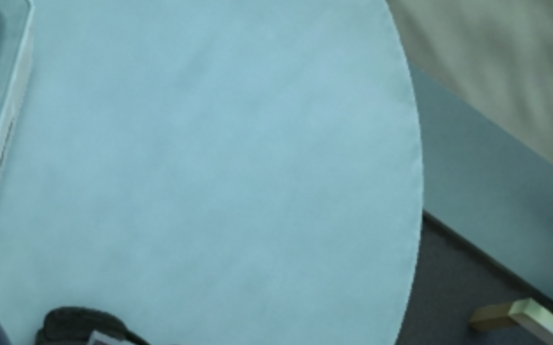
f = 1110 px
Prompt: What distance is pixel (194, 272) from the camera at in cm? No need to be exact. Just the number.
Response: 114

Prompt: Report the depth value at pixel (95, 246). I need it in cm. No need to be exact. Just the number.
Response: 111

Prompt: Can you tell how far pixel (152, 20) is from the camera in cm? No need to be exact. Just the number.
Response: 118

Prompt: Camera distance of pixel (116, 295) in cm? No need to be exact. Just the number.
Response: 111

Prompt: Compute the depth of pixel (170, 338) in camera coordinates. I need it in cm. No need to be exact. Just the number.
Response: 112

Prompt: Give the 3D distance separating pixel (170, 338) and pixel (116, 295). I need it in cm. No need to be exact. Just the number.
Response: 7

